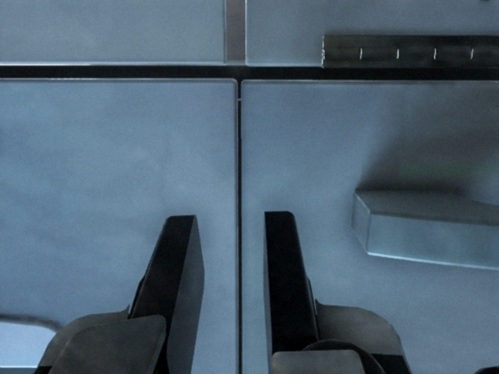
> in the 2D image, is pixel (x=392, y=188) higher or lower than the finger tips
higher
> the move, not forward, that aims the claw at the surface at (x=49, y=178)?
left: 2.0 in; up: 0.1 in
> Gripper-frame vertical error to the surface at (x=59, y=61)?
up: 1.3 in
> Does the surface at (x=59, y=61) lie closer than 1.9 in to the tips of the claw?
no
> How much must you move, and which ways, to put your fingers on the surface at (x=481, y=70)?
right: 2.6 in; up: 1.1 in; forward: 1.6 in
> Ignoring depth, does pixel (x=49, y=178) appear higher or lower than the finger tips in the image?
higher
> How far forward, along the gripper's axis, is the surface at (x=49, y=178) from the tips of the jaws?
0.9 in
